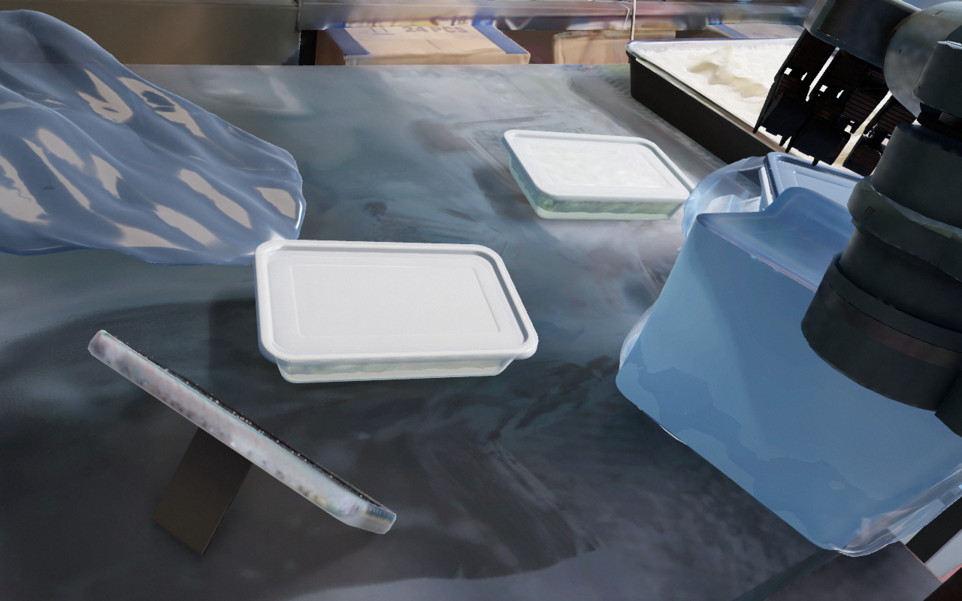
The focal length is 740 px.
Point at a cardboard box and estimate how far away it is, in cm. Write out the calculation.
Pixel: (388, 38)
Edges: (316, 46), (518, 44)
Size in pixels = √((518 - 316)² + (46 - 44)²) = 202 px
Real size ≈ 23.3 cm
Depth = focal length × real size / size in pixels = 740 × 23.3 / 202 = 85.4 cm
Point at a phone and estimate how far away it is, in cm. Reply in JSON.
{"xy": [194, 508], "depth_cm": 31.3}
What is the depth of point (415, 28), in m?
0.83
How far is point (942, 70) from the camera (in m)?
0.22
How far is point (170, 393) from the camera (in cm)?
30.0
